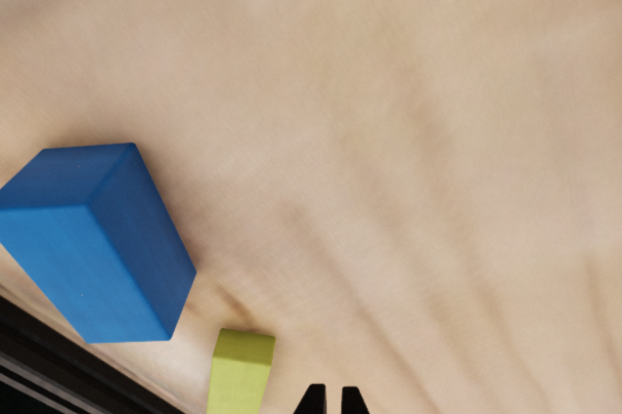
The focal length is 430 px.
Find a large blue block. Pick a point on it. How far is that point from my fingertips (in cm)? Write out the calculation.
Where the fingertips would meet: pixel (333, 392), depth ≈ 10.9 cm
Large blue block: pixel (125, 267), depth ≈ 12.0 cm
Forward = object depth - fingertip depth = 12.0 - 10.9 = 1.1 cm
Right of the fingertips ≈ -5.9 cm
Down from the fingertips ≈ -3.0 cm
Distance = √(forward² + right² + down²) = √(1.1² + (-5.9)² + (-3.0)²) = 6.7 cm
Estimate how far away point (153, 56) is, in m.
0.11
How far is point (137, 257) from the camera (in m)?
0.13
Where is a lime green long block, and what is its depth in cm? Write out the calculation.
Pixel: (239, 402)
Edge pixels: (210, 378), (264, 387)
Span in the image = √((264 - 210)² + (387 - 378)²) = 55 px
True span ≈ 2.4 cm
Distance from the camera = focal length × true span / span in the image = 430 × 2.4 / 55 = 18.8 cm
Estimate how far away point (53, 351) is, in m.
0.19
